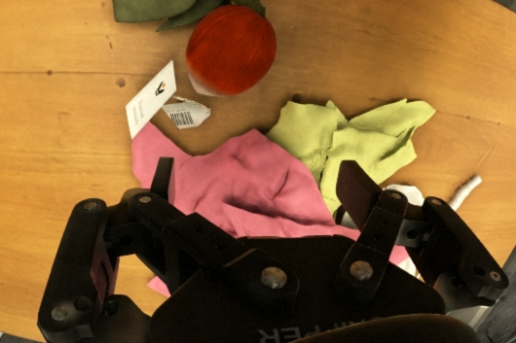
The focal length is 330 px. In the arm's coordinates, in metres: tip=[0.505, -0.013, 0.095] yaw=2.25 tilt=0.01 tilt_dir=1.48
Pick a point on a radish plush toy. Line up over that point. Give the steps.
Radish plush toy: pixel (226, 38)
Spot straight below the gripper: (235, 101)
Offset right in the image ≈ -0.015 m
Offset up in the image ≈ 0.060 m
Image right, in the arm's axes = (cos(yaw), sin(yaw)) = (cos(2.25), sin(2.25)) = (-0.628, 0.778)
Image up, in the arm's axes = (-sin(yaw), cos(yaw)) = (-0.778, -0.628)
Move = offset right * image right + offset up * image up = -0.015 * (-0.628, 0.778) + 0.060 * (-0.778, -0.628) = (-0.037, -0.049) m
New position = tip + move = (0.505, -0.013) + (-0.037, -0.049) = (0.468, -0.062) m
Length of the move = sqrt((-0.037)^2 + (-0.049)^2) = 0.061 m
Lined up to begin with (within 0.02 m)? 0.061 >= 0.02, so no
